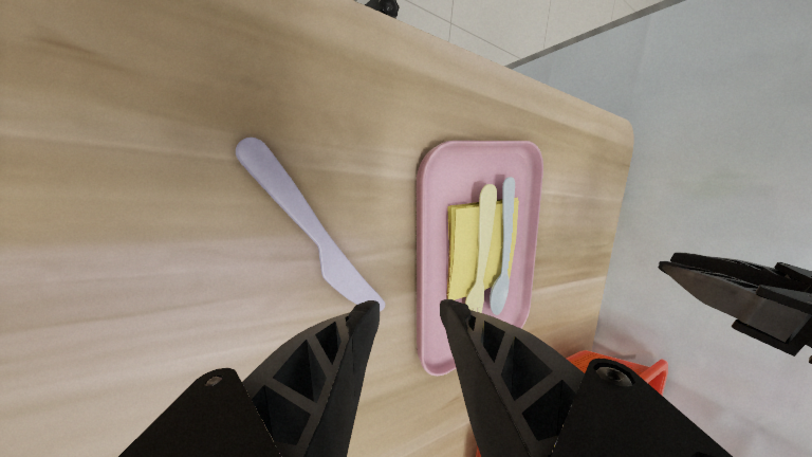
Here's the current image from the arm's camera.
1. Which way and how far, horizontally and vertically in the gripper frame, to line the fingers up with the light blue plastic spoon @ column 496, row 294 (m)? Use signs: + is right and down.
(+0.111, +0.080)
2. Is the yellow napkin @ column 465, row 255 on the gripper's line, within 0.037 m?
Nope
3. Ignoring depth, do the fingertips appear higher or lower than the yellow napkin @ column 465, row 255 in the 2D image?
Lower
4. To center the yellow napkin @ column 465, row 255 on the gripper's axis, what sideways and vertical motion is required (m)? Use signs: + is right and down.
(+0.063, +0.020)
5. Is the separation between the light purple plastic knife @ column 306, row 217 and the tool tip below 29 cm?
Yep
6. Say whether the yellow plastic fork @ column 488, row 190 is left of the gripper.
Nope
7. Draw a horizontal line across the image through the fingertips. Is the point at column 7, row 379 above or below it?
Below
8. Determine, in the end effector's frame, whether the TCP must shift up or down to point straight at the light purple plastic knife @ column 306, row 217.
up
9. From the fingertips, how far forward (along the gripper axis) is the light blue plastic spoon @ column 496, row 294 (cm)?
19.0
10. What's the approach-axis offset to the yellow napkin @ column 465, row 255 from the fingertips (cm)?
15.4
